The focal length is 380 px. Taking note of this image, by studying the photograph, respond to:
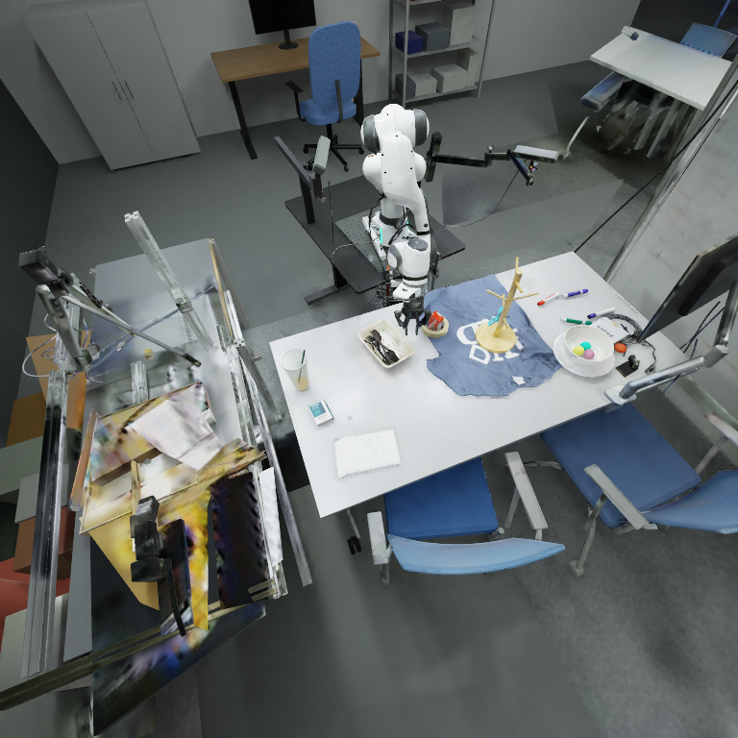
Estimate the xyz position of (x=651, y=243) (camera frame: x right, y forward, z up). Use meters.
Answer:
(1.533, 2.077, 0.679)

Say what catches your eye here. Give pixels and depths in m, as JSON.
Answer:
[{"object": "white napkin", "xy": [383, 449], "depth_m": 1.318}, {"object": "chair", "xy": [422, 506], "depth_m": 1.488}]

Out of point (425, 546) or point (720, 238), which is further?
point (720, 238)

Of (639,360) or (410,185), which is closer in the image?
(410,185)

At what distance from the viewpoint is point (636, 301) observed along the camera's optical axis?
2.273 metres

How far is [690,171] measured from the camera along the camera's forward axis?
1796 mm

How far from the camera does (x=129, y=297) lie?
6.000 feet

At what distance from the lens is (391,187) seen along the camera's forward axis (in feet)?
3.984

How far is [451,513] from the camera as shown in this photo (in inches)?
57.90

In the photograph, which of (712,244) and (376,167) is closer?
(376,167)

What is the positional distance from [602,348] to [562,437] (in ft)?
1.336

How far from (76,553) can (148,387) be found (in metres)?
0.599

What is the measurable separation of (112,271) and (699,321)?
3012mm

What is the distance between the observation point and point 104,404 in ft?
4.816

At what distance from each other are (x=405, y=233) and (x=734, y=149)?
1.413 m

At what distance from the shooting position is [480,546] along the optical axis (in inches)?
49.87

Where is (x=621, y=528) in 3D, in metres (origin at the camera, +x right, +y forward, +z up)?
(0.930, 1.413, -0.590)

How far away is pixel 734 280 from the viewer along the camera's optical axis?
1.305 m
